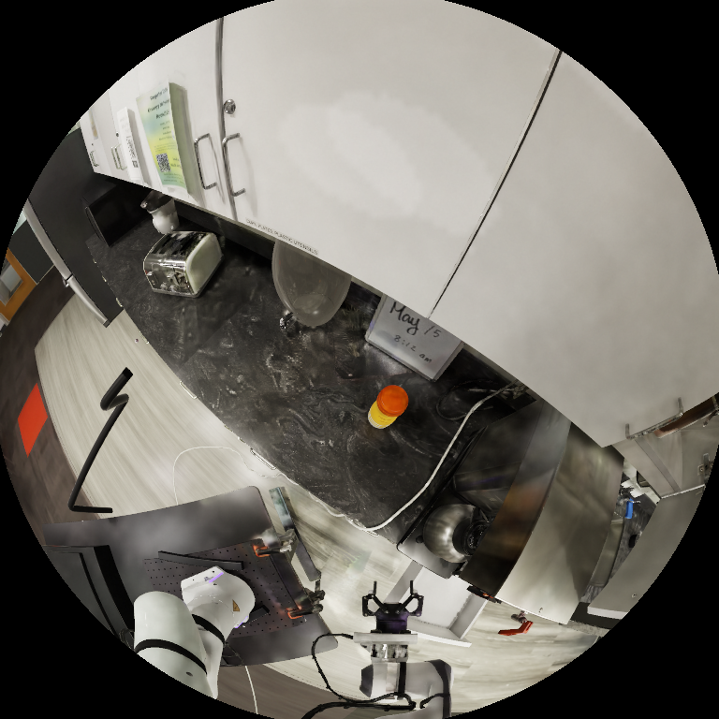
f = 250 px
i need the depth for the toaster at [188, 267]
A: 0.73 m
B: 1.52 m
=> A
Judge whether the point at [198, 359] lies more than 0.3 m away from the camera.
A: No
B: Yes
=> B
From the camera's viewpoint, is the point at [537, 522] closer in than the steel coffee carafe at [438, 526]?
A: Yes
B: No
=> A
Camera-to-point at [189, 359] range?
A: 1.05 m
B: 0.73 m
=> B
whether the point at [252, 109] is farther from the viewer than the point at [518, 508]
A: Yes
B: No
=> B
